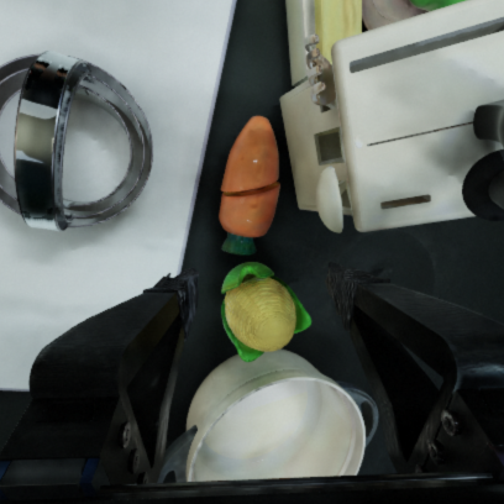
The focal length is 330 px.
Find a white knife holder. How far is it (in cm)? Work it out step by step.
Location: (393, 183)
Endpoints: (405, 19), (466, 217)
Span in the image = √((466 − 405)² + (217 − 19)²) = 207 px
True span ≈ 7.0 cm
Distance from the camera = focal length × true span / span in the image = 330 × 7.0 / 207 = 11.2 cm
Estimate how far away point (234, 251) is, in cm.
20.2
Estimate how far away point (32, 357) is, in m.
0.197
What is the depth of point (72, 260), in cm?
19.3
